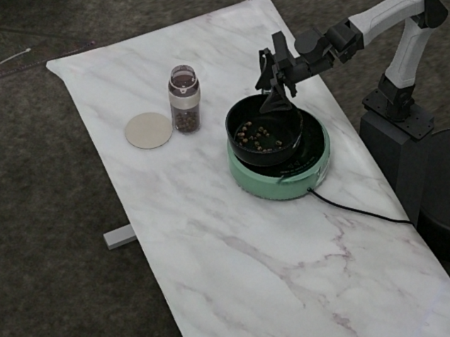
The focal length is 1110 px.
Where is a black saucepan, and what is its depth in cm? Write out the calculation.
Position in the image: (276, 125)
Endpoints: (231, 147), (299, 110)
Apparent span = √((299 − 231)² + (147 − 110)²) = 77 px
Physical span ≈ 19.6 cm
Depth = focal length × physical span / apparent span = 1110 × 19.6 / 77 = 282.5 cm
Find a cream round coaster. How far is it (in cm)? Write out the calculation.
Position in the image: (145, 134)
Endpoints: (124, 130), (172, 130)
Apparent span = 172 − 124 = 48 px
Physical span ≈ 12.7 cm
Depth = focal length × physical span / apparent span = 1110 × 12.7 / 48 = 293.7 cm
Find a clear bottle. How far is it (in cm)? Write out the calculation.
Position in the image: (187, 120)
Endpoints: (169, 99), (200, 98)
Apparent span = √((200 − 169)² + (99 − 98)²) = 31 px
Physical span ≈ 7.9 cm
Depth = focal length × physical span / apparent span = 1110 × 7.9 / 31 = 282.9 cm
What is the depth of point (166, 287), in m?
2.611
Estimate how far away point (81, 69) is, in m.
3.099
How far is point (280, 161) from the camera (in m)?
2.732
